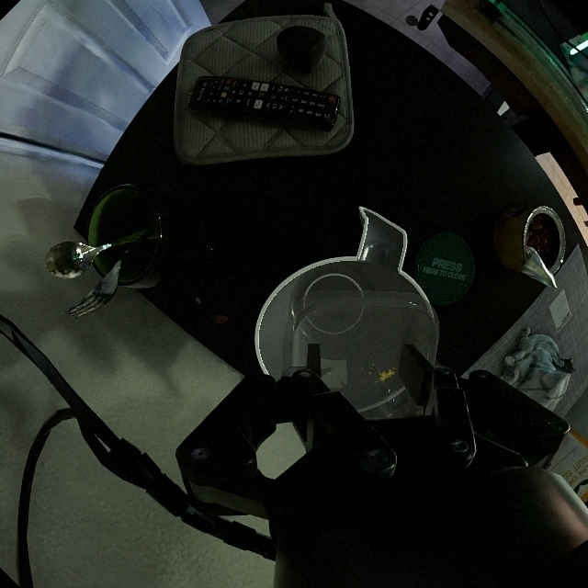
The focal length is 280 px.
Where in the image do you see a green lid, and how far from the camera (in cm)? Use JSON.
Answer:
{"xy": [439, 271], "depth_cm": 29.4}

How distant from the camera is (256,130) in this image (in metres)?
0.260

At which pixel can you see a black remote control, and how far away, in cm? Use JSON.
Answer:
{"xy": [310, 101], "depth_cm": 23.3}

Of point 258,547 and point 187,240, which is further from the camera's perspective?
point 187,240

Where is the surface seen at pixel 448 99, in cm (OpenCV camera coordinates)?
(19.9, -25.0, 25.5)

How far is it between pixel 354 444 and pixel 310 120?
0.275m

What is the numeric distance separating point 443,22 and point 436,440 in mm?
633

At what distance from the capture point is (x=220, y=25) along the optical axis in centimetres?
22.7

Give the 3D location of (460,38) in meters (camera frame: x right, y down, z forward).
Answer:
(0.311, -0.477, 0.288)

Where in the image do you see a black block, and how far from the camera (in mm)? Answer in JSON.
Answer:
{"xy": [306, 43], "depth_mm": 192}

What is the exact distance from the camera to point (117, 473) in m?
0.060

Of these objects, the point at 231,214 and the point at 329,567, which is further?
the point at 231,214

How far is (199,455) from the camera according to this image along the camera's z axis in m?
0.067

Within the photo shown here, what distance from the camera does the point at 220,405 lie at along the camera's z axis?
92 millimetres

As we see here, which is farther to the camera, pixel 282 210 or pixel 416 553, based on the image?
pixel 282 210

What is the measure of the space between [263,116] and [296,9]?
0.208 metres

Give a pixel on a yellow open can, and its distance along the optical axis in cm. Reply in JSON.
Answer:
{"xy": [516, 221], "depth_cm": 24.1}

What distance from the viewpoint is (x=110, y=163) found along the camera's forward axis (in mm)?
290

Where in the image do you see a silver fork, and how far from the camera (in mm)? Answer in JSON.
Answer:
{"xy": [104, 293], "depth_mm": 195}

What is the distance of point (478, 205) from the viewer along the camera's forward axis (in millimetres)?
281

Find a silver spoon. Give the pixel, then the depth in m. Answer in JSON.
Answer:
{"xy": [68, 266], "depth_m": 0.181}

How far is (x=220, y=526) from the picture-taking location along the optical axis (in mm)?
68

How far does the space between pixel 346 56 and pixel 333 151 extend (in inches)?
5.17
